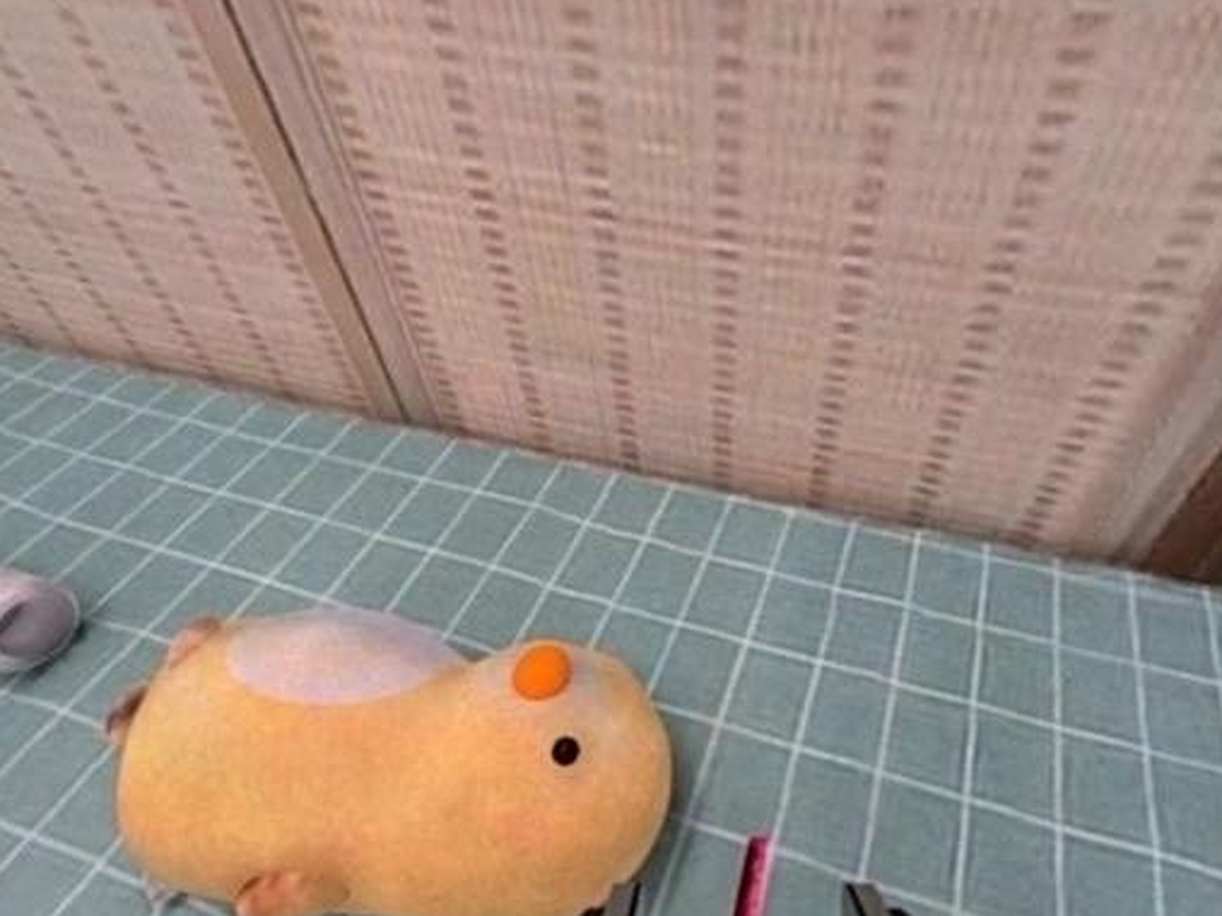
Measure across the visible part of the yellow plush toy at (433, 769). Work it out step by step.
Real size: about 18.7 cm
Edges: (123, 763), (669, 775)
Apparent size = sqrt((669 - 123)^2 + (775 - 763)^2) = 546 px
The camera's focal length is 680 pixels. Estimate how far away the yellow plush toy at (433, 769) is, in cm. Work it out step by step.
Distance from the camera = focal length * real size / apparent size = 680 * 18.7 / 546 = 23.3 cm
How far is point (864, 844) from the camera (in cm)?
29.3
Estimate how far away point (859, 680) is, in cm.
34.4
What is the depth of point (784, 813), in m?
0.302
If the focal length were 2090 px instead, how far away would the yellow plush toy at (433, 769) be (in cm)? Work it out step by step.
Distance from the camera = focal length * real size / apparent size = 2090 * 18.7 / 546 = 71.6 cm
